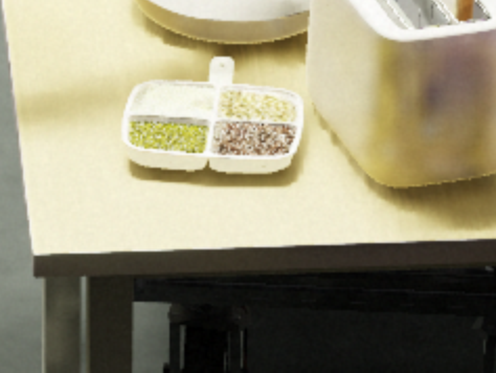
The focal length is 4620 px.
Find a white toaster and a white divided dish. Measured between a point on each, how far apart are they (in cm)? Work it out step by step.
White toaster: at (436, 107), depth ≈ 414.3 cm
White divided dish: at (216, 72), depth ≈ 435.5 cm
Gap in the image plane ≈ 18.9 cm
Depth gap = 435.5 − 414.3 = 21.2 cm
Straight-line distance = √(gap in the image plane² + depth gap²) = √(18.9² + 21.2²) = 28.4 cm
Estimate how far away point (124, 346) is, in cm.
420.3
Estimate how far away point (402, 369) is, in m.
5.305
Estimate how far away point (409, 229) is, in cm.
413.3
